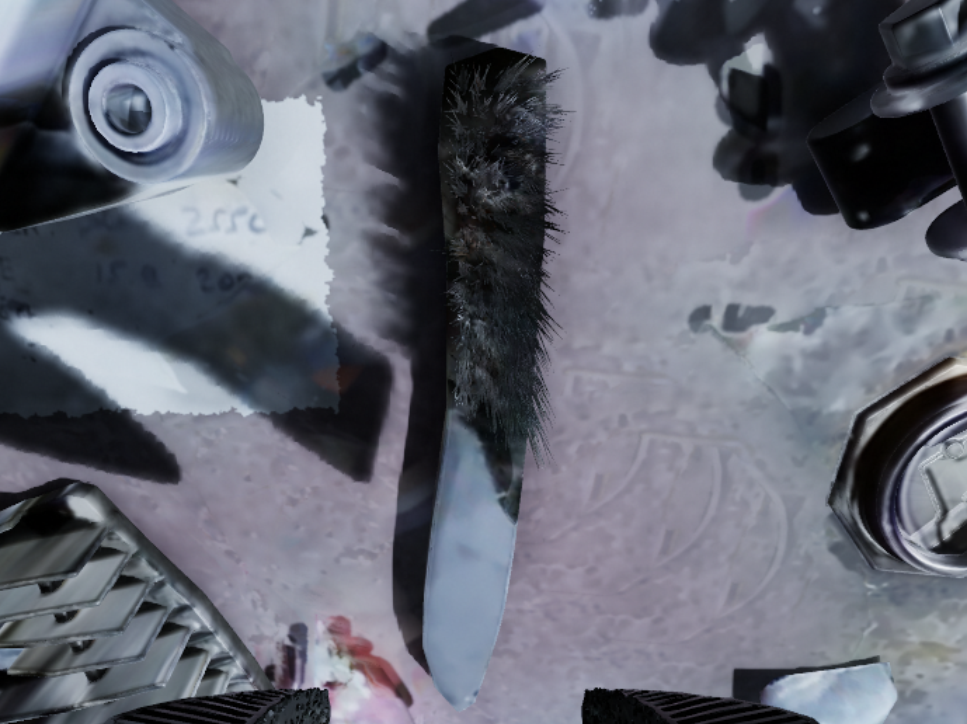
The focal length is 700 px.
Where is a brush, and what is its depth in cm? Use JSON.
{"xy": [463, 637], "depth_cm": 22.8}
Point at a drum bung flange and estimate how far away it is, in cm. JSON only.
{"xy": [861, 470], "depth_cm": 22.2}
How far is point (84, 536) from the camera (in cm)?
21.5
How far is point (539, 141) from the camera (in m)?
0.174
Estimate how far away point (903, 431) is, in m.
0.212
